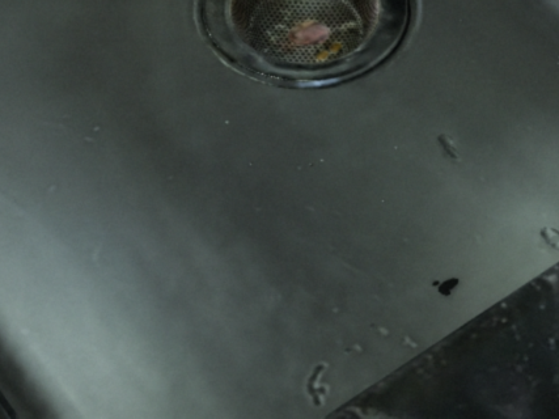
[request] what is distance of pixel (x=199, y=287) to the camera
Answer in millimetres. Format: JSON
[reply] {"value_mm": 641}
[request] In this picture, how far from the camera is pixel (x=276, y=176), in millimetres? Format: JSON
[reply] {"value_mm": 682}
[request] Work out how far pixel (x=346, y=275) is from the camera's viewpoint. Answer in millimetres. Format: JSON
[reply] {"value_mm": 644}
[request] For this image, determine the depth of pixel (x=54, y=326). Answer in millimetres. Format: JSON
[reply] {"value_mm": 628}
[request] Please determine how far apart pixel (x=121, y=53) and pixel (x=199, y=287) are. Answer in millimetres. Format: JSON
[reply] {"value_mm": 154}
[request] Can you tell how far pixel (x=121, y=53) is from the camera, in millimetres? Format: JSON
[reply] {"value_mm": 733}
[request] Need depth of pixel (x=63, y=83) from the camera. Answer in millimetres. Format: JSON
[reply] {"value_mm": 719}
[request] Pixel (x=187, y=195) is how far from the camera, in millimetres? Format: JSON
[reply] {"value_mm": 674}
